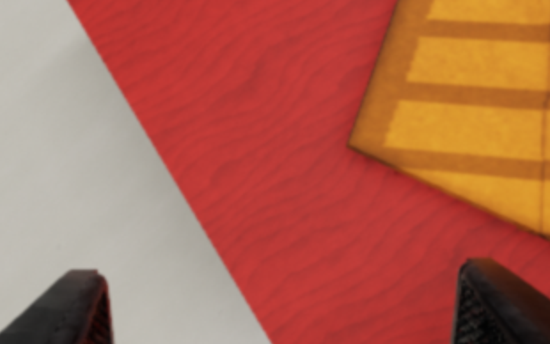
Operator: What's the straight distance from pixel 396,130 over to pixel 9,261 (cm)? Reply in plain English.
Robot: Approximately 24.9 cm.
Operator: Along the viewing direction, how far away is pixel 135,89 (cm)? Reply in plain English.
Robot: About 29.9 cm.
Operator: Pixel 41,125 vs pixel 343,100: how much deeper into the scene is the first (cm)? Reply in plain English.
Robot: Just about 14.2 cm.
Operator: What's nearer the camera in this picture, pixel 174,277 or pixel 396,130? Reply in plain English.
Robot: Pixel 396,130 is the nearer one.
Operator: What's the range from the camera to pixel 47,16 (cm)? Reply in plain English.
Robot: About 43.5 cm from the camera.
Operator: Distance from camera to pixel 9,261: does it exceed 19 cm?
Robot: yes
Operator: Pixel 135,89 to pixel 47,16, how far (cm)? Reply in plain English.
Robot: Just about 16.9 cm.
